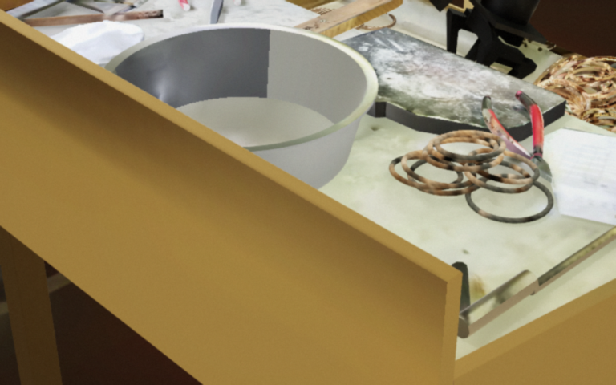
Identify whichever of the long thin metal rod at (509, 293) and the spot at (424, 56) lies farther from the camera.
The spot at (424, 56).
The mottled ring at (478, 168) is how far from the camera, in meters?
1.002 metres.
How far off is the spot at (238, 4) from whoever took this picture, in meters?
1.352 metres.
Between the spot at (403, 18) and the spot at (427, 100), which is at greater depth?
The spot at (403, 18).
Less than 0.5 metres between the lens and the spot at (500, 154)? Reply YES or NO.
NO.
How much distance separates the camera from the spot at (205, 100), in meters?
1.119 metres.
